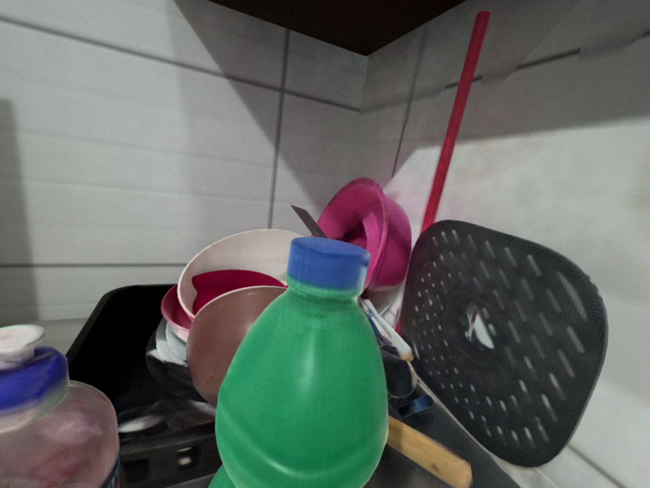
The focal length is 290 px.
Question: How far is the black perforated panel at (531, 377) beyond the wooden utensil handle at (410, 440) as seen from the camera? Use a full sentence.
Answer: Taking the wooden utensil handle at (410, 440) as the reference, the black perforated panel at (531, 377) is farther away by 6.9 cm.

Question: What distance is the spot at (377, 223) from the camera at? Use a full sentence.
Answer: In camera coordinates, the spot at (377, 223) has a depth of 50.9 cm.

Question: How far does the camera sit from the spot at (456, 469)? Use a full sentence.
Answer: Looking through the camera, the spot at (456, 469) is about 15.4 cm away.

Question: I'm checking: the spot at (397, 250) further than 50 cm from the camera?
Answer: no

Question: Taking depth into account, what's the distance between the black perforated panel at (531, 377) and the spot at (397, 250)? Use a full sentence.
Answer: The distance from the black perforated panel at (531, 377) to the spot at (397, 250) is 19.0 cm.

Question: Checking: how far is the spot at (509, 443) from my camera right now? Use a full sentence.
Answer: The spot at (509, 443) lies at roughly 27.1 cm from the camera.

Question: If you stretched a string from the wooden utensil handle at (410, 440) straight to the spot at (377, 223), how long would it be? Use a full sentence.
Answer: Taking depth into account, the wooden utensil handle at (410, 440) and the spot at (377, 223) are 36.4 cm apart.

